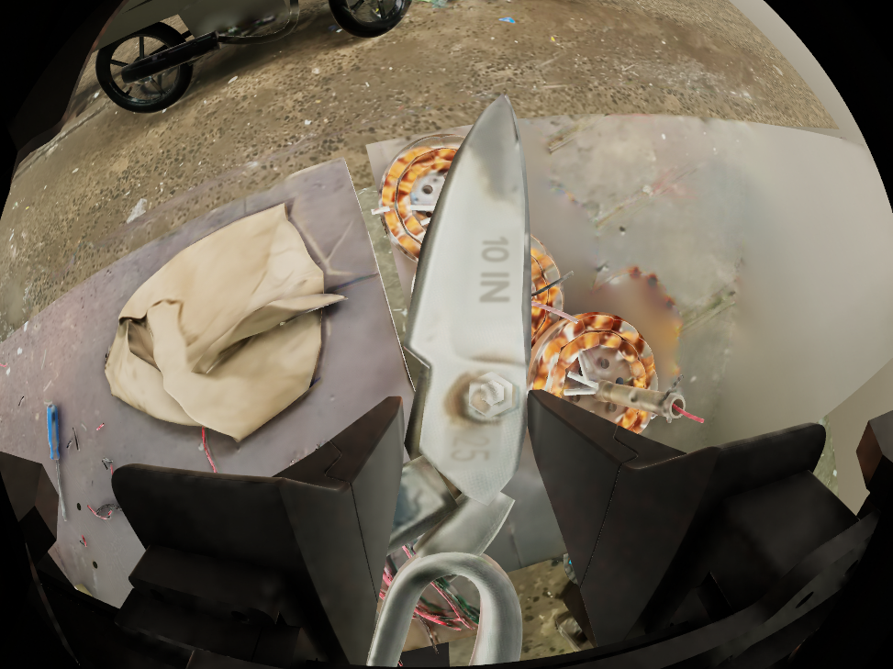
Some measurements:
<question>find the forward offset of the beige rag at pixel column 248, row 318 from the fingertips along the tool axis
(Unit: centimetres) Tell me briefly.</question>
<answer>About 16.9 centimetres.</answer>
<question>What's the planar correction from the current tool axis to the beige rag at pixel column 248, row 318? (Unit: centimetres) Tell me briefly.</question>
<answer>Go 14.8 centimetres to the left and 2.0 centimetres down.</answer>
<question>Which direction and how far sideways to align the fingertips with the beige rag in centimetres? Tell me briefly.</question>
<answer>14.8 centimetres to the left, more or less.</answer>
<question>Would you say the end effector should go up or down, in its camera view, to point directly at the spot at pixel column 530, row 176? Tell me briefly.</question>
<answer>Up, as the camera sees it.</answer>
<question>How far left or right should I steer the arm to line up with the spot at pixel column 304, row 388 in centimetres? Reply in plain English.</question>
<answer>10.6 centimetres to the left to line up with the spot at pixel column 304, row 388.</answer>
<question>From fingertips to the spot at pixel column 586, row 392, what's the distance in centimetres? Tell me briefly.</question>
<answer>The spot at pixel column 586, row 392 is 19.7 centimetres away.</answer>
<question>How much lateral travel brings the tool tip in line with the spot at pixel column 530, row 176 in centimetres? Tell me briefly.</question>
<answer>Should be 9.8 centimetres to the right.</answer>
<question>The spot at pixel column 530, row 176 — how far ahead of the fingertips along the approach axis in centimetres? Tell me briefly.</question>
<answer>Something like 30.8 centimetres.</answer>
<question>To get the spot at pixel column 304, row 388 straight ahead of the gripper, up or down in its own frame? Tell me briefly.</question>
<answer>Move the gripper down.</answer>
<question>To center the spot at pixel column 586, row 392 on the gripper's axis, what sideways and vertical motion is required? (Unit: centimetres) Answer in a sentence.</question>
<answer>It's 11.1 centimetres to the right and 7.0 centimetres down in the gripper's frame.</answer>
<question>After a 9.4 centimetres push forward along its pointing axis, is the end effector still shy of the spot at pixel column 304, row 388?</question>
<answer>yep</answer>
